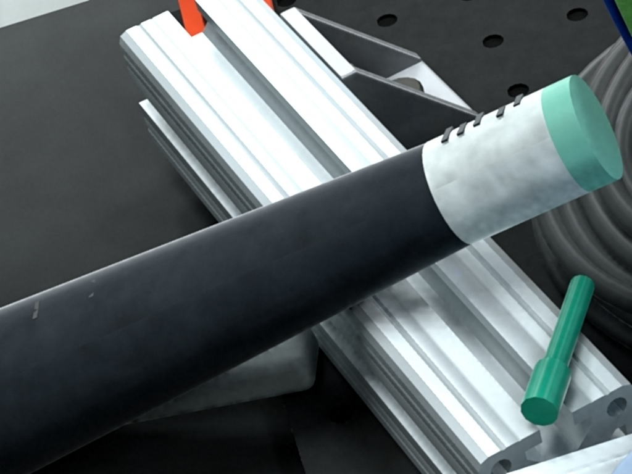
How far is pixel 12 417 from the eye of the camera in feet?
1.93

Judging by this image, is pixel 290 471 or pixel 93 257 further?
pixel 93 257

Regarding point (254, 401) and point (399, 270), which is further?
point (254, 401)

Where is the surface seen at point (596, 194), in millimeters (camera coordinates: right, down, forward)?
(70, -11, 620)

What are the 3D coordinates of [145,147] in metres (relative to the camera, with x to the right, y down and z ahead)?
(-0.050, -0.026, 0.732)

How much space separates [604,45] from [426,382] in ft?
0.58

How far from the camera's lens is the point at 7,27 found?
79.5 cm

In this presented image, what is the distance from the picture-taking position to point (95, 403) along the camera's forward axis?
58.3 cm

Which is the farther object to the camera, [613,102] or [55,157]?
[55,157]

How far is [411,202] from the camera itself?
1.813 feet

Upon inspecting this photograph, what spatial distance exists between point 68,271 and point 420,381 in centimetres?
16.8

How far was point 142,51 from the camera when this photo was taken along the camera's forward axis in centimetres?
67.6

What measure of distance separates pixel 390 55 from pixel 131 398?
159 millimetres

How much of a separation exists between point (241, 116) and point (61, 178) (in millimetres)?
102

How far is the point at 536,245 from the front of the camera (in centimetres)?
64.4

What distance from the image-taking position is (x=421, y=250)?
21.93 inches

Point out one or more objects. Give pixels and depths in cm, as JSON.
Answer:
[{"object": "green cylindrical rod", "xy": [539, 387], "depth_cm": 53.5}, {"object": "dark grey cylinder", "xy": [357, 232], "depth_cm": 55.7}]

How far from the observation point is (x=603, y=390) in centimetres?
54.4
